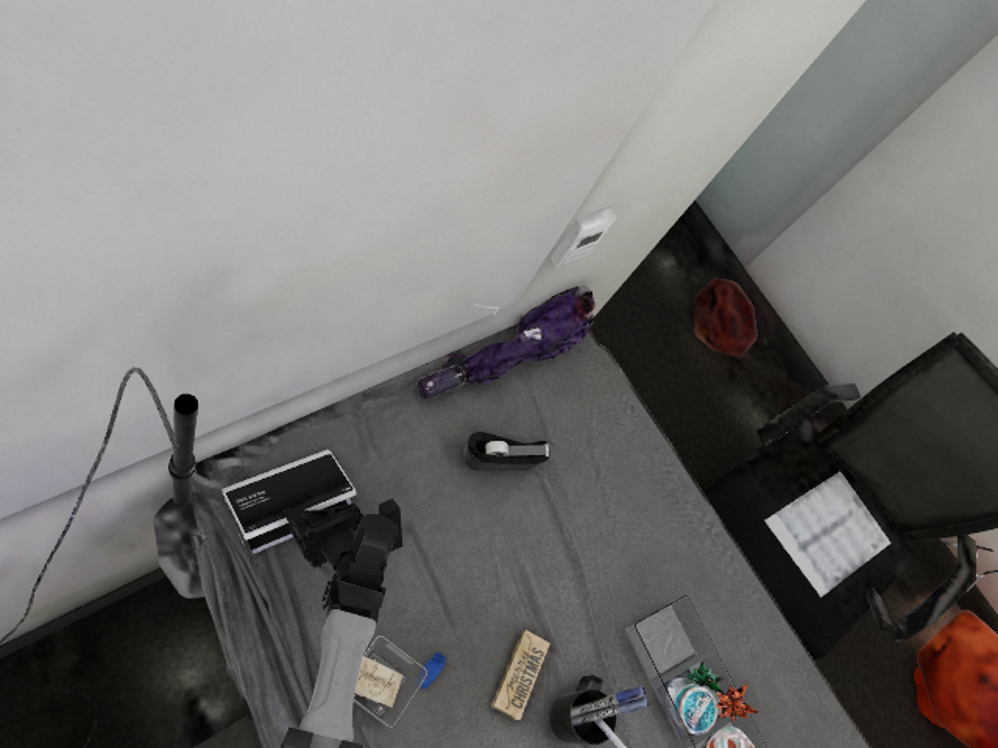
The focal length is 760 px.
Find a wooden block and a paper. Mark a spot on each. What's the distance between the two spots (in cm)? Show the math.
Wooden block: at (510, 703), depth ≈ 125.7 cm
Paper: at (833, 525), depth ≈ 197.8 cm
Gap in the image plane ≈ 87.0 cm
Depth gap = 197.8 − 125.7 = 72.1 cm
Distance = √(gap in the image plane² + depth gap²) = √(87.0² + 72.1²) = 113.0 cm
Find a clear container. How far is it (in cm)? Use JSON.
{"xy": [390, 650], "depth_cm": 120.7}
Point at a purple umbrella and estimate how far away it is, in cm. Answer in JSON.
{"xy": [563, 309], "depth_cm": 154.3}
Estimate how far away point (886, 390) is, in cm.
185.3
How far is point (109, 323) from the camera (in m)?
0.778
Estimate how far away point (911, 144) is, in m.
2.141
